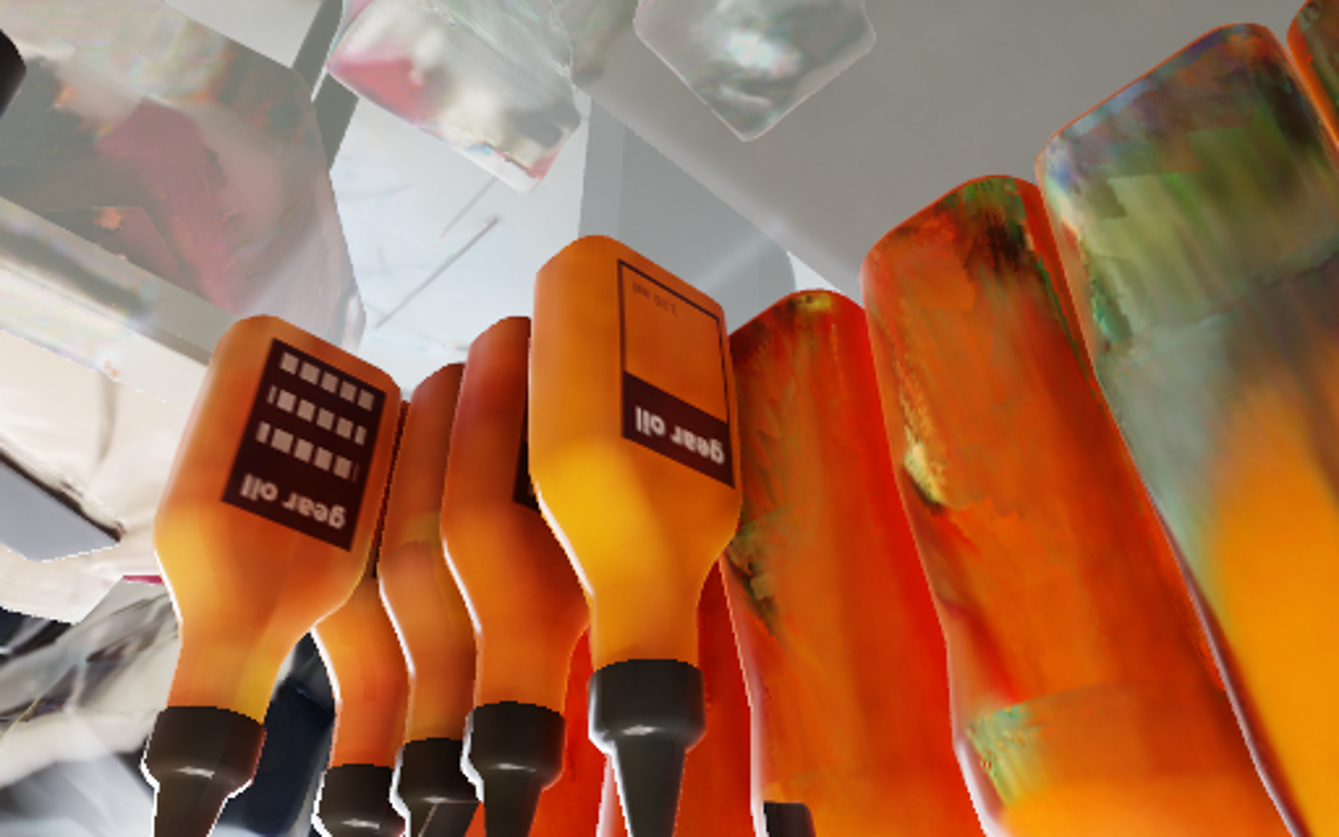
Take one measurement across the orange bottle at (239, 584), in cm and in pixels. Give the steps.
True size ≈ 4.6 cm
Edges: (154, 557), (331, 613)
Size in pixels = √((331 − 154)² + (613 − 557)²) = 186 px
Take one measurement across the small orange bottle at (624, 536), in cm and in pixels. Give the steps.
True size ≈ 4.5 cm
Edges: (554, 536), (734, 536)
Size in pixels = 734 − 554 = 180 px
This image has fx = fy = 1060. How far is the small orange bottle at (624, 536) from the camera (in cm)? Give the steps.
Depth = focal length × true size ÷ size in pixels = 1060 × 4.5 ÷ 180 = 26.5 cm
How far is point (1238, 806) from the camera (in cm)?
18.3
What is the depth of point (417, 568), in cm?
28.3
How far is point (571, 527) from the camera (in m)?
0.25
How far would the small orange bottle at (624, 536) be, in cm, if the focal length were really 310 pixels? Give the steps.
Depth = focal length × true size ÷ size in pixels = 310 × 4.5 ÷ 180 = 7.8 cm
